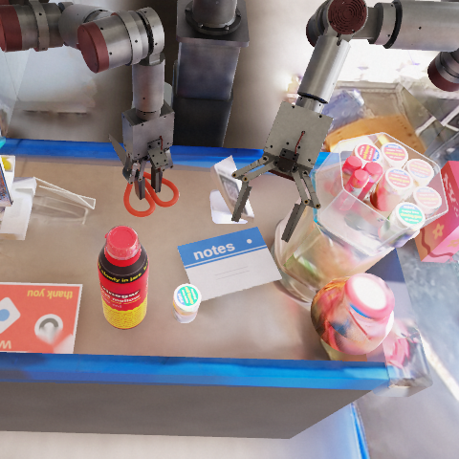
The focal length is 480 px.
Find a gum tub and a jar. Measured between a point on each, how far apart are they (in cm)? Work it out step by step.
Gum tub: at (383, 196), depth ≈ 85.6 cm
Jar: at (370, 337), depth ≈ 86.9 cm
Difference in the image plane ≈ 25.6 cm
Depth difference = 86.9 − 85.6 = 1.3 cm
Straight-line distance = √(difference in the image plane² + depth difference²) = √(25.6² + 1.3²) = 25.6 cm
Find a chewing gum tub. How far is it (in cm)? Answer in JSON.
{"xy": [412, 215], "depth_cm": 79.6}
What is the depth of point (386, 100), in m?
2.083
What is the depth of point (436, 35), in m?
0.731
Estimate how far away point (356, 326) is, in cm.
86.2
